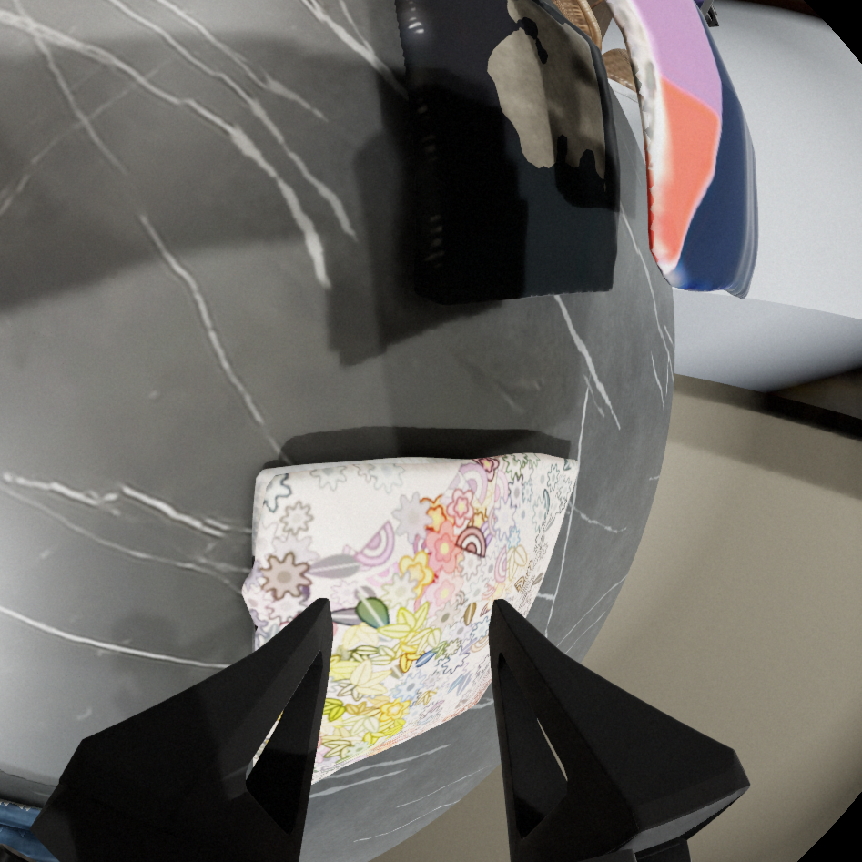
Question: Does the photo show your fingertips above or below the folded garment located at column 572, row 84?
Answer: below

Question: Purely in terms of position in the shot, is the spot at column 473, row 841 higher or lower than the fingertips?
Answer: lower

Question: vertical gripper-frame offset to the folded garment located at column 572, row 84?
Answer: 251 millimeters up

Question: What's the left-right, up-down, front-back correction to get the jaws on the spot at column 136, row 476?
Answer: 123 millimeters left; 11 millimeters up; 55 millimeters forward

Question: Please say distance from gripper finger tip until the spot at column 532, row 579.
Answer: ~278 millimeters

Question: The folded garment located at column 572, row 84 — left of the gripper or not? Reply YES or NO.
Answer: NO

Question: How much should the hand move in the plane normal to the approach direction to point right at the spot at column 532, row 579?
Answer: 111 millimeters right; 158 millimeters down

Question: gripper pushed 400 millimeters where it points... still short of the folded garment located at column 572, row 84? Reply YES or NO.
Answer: NO

